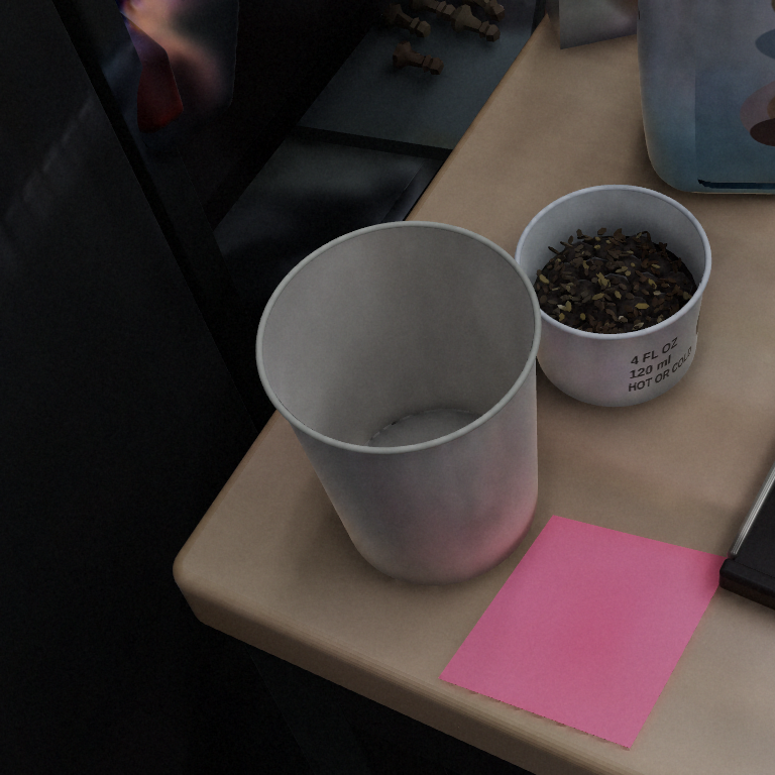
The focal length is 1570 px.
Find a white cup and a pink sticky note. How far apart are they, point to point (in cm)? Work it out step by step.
White cup: pixel (428, 356), depth ≈ 63.7 cm
Pink sticky note: pixel (594, 616), depth ≈ 60.9 cm
Offset in the image plane ≈ 12.1 cm
Depth offset = 63.7 − 60.9 = 2.8 cm
Straight-line distance = √(offset in the image plane² + depth offset²) = √(12.1² + 2.8²) = 12.4 cm
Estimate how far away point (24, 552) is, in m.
0.967
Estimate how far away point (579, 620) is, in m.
0.609
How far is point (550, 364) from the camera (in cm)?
66.1
